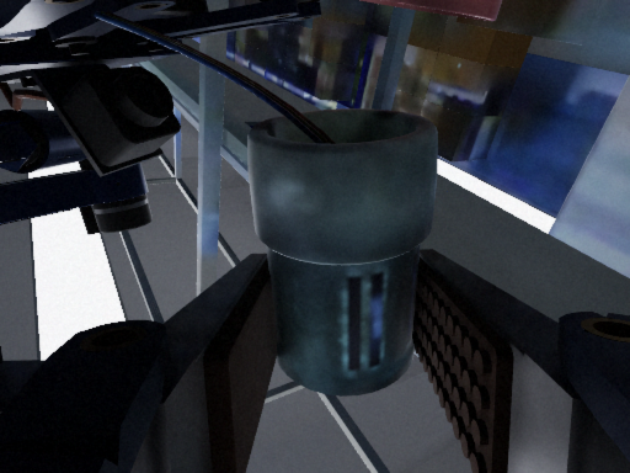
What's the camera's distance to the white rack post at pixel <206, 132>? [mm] 847mm.
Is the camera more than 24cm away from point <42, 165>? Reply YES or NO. YES.
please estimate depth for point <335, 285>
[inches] 2.9in.
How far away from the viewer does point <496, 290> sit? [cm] 6.7cm.
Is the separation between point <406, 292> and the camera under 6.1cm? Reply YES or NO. NO.
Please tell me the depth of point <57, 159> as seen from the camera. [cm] 41.6cm.
